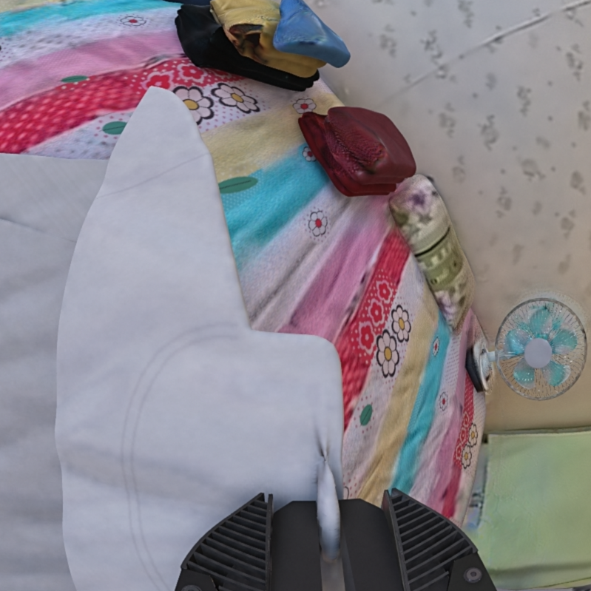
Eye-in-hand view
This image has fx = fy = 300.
Prompt: 200 millimetres: is the folded dark red garment at (385,157) farther than that from the camera?
Response: Yes

Prompt: Depth of the green floral pillow at (427,217) from the viewer in mm?
Response: 761

Prompt: Along the viewing direction, how far away is the surface at (462,12) in mm?
Response: 434

Prompt: Is it the surface at (477,518) or the folded blue garment at (288,38) that's farther from the camera?
Response: surface at (477,518)

Prompt: Tell me how far into the scene the surface at (571,261) sits, measured from the camera. I need it in mm.
Response: 712

Prompt: I'd like the distance from the camera to the surface at (508,75). I need it in mm.
Response: 495

Prompt: How far does the camera sit from the surface at (449,319) in mm?
Response: 828

Prompt: Depth estimate for the surface at (261,427), please. I need it in mm.
Response: 105

